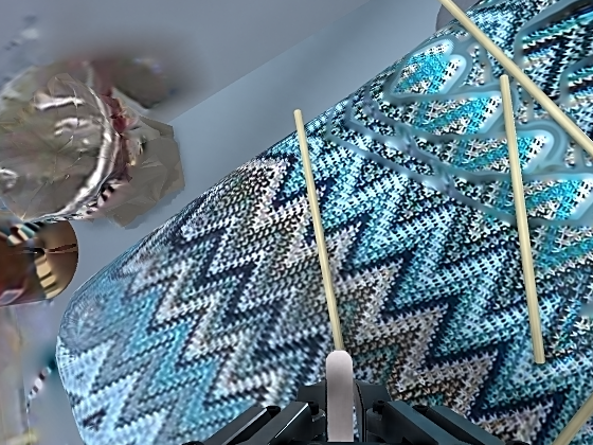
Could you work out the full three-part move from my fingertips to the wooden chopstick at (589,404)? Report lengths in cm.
15.4 right, then 3.1 down, then 6.1 forward

